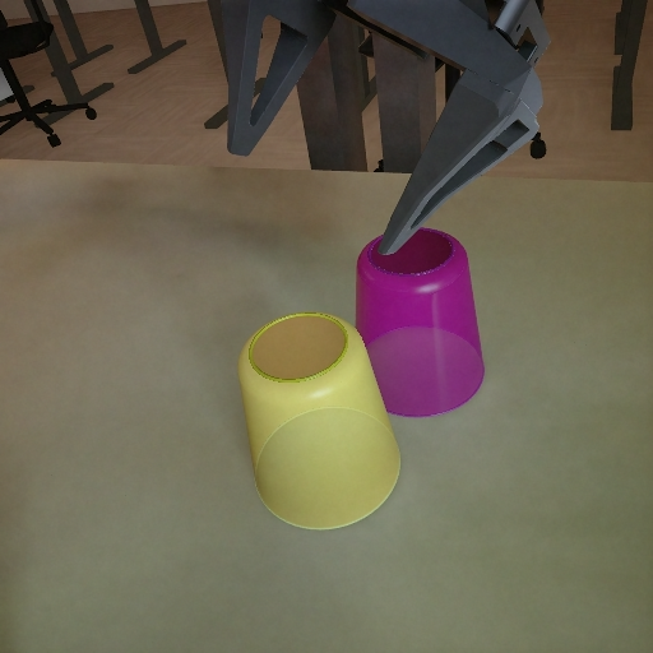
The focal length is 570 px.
Q: Tell which is farther away: the spot at <625, 198> or the yellow plastic cup seen at <315, 427>.
A: the spot at <625, 198>
Q: Tell which is farther away: the spot at <106, 441> or the spot at <486, 495>.
A: the spot at <106, 441>
Q: Tell which is farther away: the spot at <436, 626> or the spot at <506, 112>.
A: the spot at <436, 626>
Q: Tell which is farther away: the spot at <533, 116> or the spot at <254, 281>.
A: the spot at <254, 281>
